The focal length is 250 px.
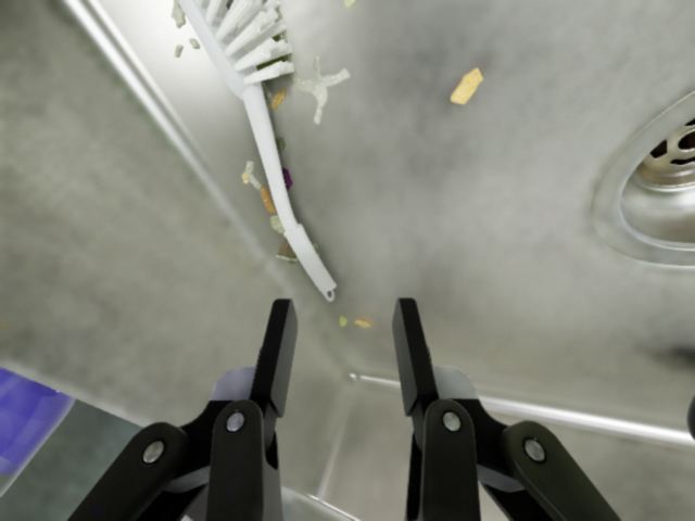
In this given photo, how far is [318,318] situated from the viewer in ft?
1.057

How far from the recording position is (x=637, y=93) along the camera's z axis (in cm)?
10.7

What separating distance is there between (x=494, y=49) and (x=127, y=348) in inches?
10.28

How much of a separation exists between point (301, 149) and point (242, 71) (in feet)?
0.168

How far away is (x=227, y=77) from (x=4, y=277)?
147mm

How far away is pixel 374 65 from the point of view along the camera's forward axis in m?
0.127

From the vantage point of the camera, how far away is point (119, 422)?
375mm

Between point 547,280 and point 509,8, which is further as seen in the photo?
point 547,280

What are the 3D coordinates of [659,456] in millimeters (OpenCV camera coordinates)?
(293, 184, 233)

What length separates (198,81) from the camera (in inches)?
6.24

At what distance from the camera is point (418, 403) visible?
0.075m

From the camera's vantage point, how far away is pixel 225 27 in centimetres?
11.5

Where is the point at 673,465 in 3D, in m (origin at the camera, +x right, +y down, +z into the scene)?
(0.298, 0.187, 0.226)

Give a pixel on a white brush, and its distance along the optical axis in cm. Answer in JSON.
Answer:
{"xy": [218, 33], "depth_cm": 11.8}

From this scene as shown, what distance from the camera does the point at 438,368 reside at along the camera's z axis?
0.080 metres

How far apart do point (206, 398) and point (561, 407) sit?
1.199ft

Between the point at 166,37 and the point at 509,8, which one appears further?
the point at 166,37

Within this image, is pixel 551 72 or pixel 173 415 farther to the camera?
pixel 173 415
